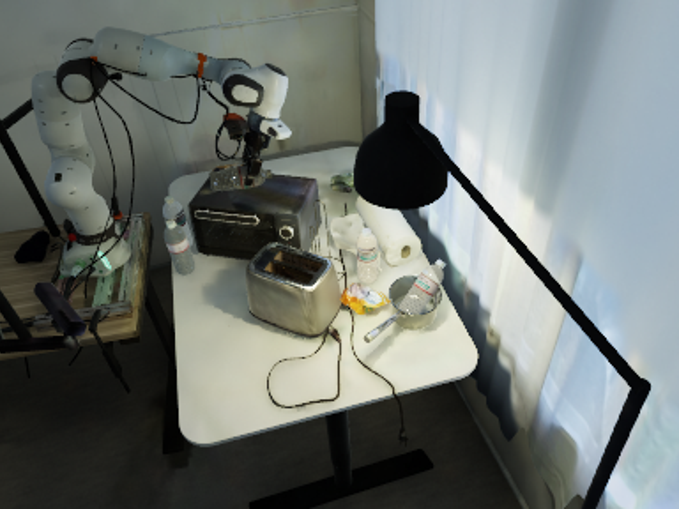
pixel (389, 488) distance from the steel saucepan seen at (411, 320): 0.80 m.
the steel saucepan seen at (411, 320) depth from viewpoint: 1.51 m.
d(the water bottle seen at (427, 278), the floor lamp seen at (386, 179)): 0.57 m.
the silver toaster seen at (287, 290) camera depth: 1.46 m.
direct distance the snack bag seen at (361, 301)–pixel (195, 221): 0.59 m.
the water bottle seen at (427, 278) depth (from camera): 1.51 m.
